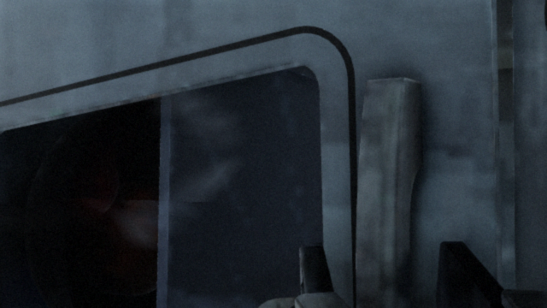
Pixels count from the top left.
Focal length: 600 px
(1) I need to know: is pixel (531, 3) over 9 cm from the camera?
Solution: yes
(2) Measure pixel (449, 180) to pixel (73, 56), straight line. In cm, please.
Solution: Close to 16.9 cm.
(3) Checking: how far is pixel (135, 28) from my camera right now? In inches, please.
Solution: I'd say 9.6 in.
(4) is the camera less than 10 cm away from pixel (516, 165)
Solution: no
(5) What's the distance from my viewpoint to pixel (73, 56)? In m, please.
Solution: 0.262 m.
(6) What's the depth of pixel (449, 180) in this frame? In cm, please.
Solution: Somewhere near 18.3 cm.
